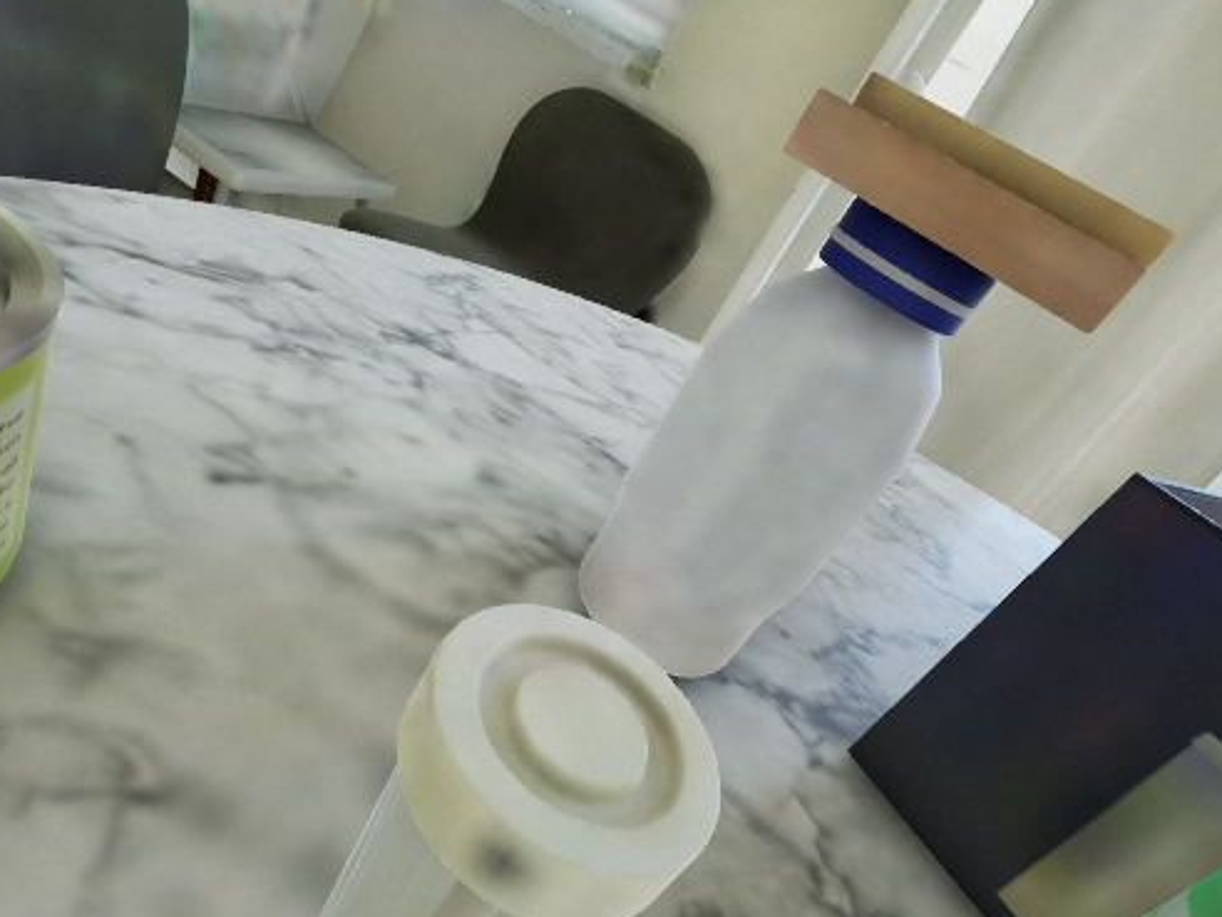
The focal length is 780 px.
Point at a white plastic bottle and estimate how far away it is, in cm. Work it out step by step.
Pixel: (716, 468)
Edges: (660, 415), (849, 534)
Span in pixels = √((849 - 660)² + (534 - 415)²) = 223 px
Actual span ≈ 5.9 cm
Distance from the camera = focal length × actual span / span in pixels = 780 × 5.9 / 223 = 20.6 cm
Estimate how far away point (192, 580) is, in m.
0.180
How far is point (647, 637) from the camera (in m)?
0.224
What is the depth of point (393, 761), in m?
0.167
